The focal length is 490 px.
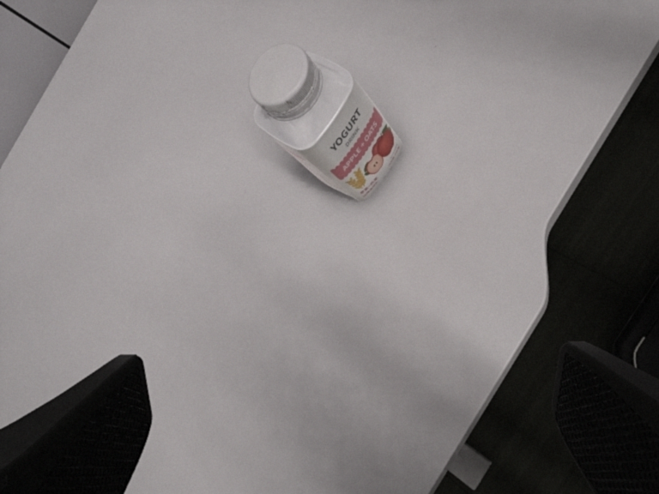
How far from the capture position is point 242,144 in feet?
1.445

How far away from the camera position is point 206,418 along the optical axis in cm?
39.0

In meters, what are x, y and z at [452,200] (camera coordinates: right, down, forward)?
(0.086, -0.033, 0.345)

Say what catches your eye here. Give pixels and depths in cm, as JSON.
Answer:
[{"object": "bottle cap", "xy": [286, 63], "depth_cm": 27.5}, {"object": "yogurt drink bottle", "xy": [330, 136], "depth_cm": 29.5}]

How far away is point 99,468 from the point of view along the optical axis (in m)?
0.100

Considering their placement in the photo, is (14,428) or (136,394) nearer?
(14,428)

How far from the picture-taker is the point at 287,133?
11.56 inches

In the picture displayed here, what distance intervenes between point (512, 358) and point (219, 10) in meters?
0.423

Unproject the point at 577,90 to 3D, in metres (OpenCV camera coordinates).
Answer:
(0.163, -0.103, 0.326)

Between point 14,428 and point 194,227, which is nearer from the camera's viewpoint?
point 14,428

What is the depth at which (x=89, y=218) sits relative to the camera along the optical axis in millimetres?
506

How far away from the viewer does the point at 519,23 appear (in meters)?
0.354

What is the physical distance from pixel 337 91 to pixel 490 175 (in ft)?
0.408

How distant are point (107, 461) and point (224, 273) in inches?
12.45

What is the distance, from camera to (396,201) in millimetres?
363

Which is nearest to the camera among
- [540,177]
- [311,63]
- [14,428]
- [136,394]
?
[14,428]

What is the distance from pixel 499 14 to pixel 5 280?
0.553 m

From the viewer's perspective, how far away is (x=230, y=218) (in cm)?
42.7
